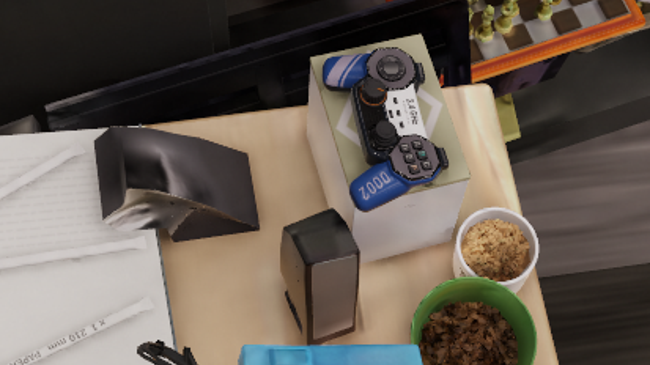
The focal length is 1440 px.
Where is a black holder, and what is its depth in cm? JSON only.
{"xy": [128, 165], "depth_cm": 132.5}
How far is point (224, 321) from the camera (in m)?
1.402
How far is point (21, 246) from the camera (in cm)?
134.5
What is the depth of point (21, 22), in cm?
167.7
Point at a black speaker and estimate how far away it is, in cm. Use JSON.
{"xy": [331, 266], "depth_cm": 127.9}
